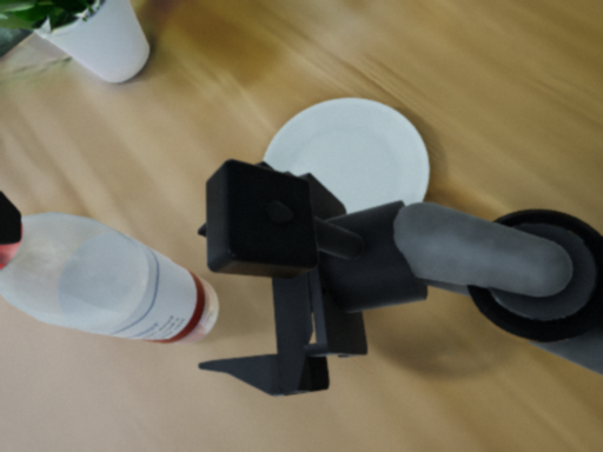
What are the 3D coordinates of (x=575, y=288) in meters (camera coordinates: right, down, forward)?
(0.109, 0.025, 0.160)

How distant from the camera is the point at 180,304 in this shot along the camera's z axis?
0.28m

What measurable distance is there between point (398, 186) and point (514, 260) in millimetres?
200

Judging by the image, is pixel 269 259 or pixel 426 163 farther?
pixel 426 163

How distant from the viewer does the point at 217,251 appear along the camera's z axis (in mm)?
148

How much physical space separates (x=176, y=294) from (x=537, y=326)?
0.21 metres

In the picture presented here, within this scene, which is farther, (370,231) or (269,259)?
(370,231)

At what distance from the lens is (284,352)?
20.4 centimetres

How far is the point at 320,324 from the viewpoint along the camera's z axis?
200mm

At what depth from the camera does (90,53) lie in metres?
0.41

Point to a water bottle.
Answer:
[117, 283]

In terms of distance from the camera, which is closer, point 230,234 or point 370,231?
point 230,234

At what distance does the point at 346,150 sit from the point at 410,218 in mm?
194

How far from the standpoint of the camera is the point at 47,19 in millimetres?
389

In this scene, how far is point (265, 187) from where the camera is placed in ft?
0.52

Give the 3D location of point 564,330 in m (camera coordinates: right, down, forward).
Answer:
(0.106, 0.042, 0.161)

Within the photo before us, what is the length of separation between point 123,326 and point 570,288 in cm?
23.1

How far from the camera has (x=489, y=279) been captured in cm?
17.0
